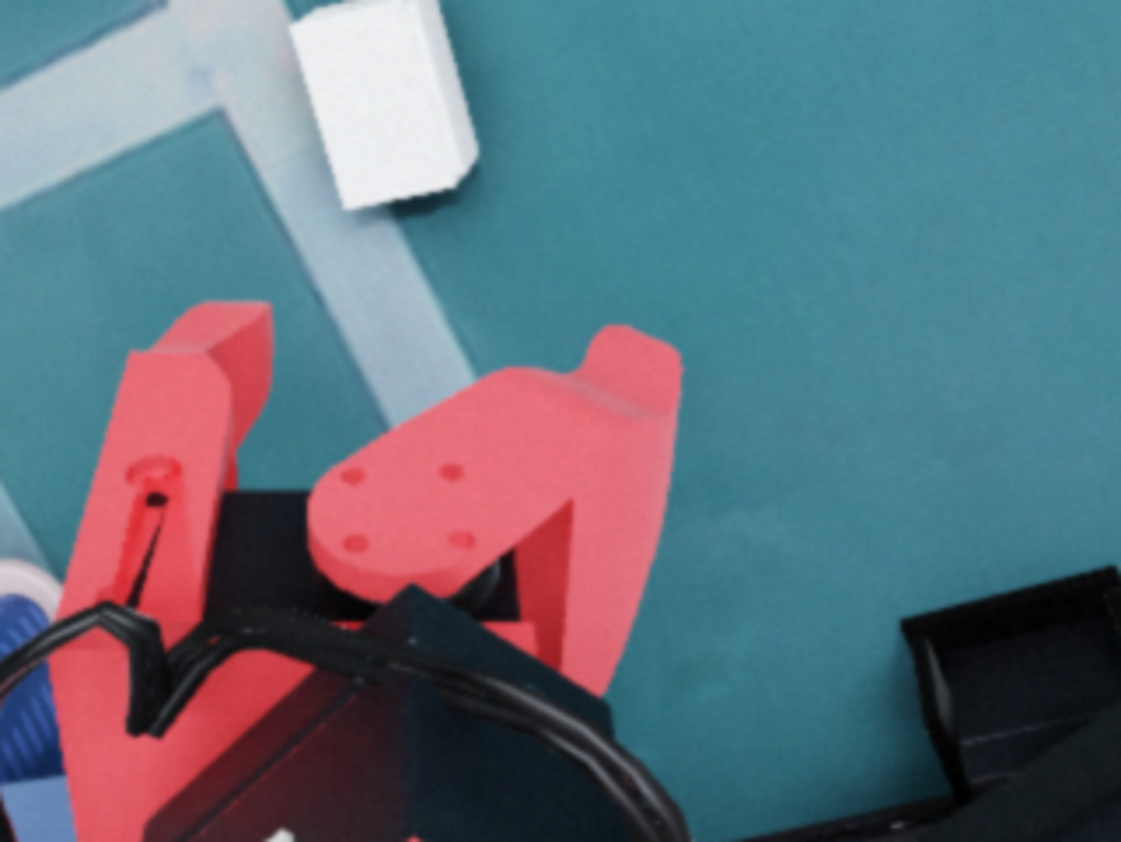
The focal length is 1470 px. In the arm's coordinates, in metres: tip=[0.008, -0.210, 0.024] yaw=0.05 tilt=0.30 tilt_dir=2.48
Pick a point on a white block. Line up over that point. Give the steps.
White block: at (385, 117)
Going straight down, the gripper lands at: (496, 156)
Offset right in the picture ≈ -0.016 m
Offset up in the picture ≈ 0.010 m
Picture right, in the arm's axes = (cos(yaw), sin(yaw)) = (cos(0.05), sin(0.05)) = (0.999, 0.050)
Picture up, in the arm's axes = (-sin(yaw), cos(yaw)) = (-0.050, 0.999)
Move = offset right · picture right + offset up · picture up = -0.016 · (0.999, 0.050) + 0.010 · (-0.050, 0.999) = (-0.016, 0.009) m
Goal = tip + move = (0.008, -0.210) + (-0.016, 0.009) = (-0.008, -0.201) m
Length of the move = √((-0.016)² + 0.009²) = 0.018 m
Lined up already (within 0.02 m)? 0.018 < 0.02, so yes
